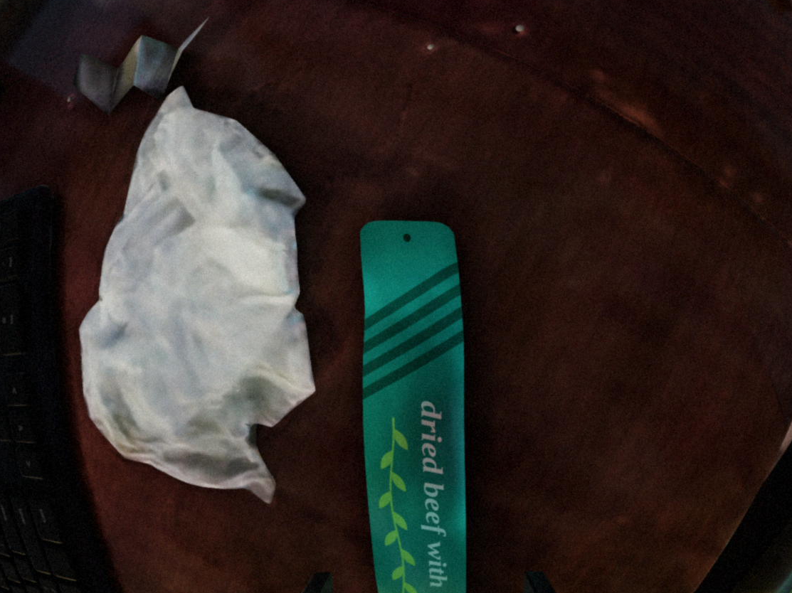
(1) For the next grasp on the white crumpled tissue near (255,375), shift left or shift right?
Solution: Left
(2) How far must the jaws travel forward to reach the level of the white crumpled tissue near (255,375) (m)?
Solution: 0.008 m
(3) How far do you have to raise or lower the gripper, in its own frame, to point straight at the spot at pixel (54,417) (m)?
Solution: Up by 0.053 m
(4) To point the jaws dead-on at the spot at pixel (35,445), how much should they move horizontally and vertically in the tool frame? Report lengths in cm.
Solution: Left by 20.0 cm; up by 3.7 cm
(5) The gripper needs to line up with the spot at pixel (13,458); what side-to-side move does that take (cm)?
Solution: Left by 22.3 cm
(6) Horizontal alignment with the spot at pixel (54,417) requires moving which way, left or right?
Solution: Left
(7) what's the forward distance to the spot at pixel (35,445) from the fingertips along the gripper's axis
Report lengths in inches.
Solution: 0.3 in
